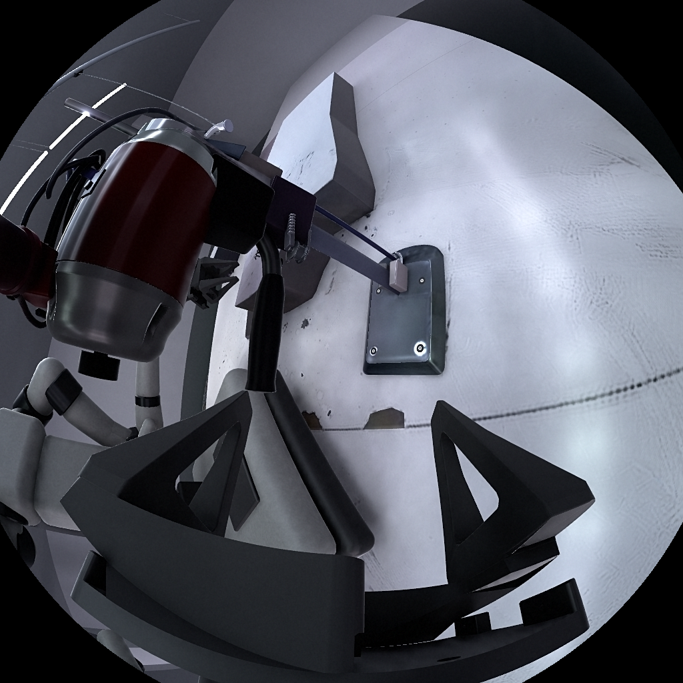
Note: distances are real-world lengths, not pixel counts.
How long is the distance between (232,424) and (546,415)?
0.365 meters

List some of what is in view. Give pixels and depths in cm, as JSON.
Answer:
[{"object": "large grey angular slab", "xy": [317, 158], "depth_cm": 62.4}, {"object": "black power cord", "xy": [161, 112], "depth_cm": 14.6}]

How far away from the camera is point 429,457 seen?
1.256 ft

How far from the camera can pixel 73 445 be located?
29.1 centimetres

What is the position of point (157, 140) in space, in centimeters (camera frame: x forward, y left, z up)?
(14.6, 16.2, 17.7)

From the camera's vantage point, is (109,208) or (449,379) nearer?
(109,208)

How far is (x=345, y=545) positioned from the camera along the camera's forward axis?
0.326 m

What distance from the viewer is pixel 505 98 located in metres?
0.358

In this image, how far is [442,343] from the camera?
410 millimetres

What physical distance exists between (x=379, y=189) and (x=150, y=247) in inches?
24.48

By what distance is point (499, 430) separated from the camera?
315 mm

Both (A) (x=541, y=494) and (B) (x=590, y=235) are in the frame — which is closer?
(A) (x=541, y=494)

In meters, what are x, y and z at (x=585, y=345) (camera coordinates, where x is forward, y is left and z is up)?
(0.246, -0.321, -0.005)

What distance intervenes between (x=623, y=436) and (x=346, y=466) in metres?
0.490

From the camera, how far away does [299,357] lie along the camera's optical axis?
70.9 centimetres

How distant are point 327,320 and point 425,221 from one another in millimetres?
327

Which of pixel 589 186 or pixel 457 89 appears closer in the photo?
pixel 589 186

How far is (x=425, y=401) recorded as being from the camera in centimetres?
41.6
